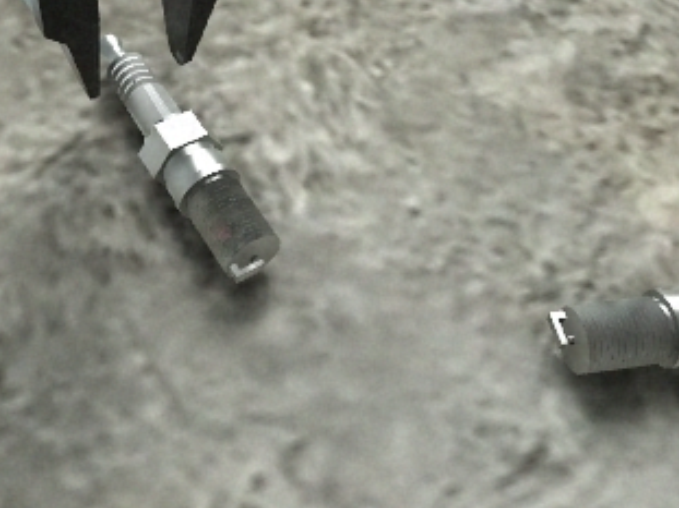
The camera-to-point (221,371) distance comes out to 19.9cm.
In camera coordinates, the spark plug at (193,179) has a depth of 20.5cm.
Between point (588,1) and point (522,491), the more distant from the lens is point (588,1).
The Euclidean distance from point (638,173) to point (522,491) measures 8.8cm.
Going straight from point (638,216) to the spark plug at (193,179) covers 10.6cm.
